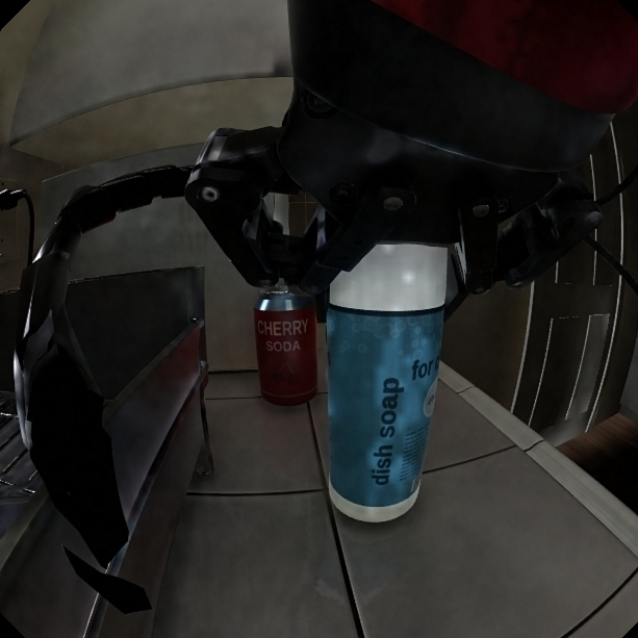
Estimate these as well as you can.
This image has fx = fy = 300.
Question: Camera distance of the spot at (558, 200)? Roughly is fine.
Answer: Approximately 0.07 meters.

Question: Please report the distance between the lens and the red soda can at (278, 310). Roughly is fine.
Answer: Approximately 0.28 meters.

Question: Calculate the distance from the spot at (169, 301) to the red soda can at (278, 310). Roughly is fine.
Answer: Approximately 0.11 meters.

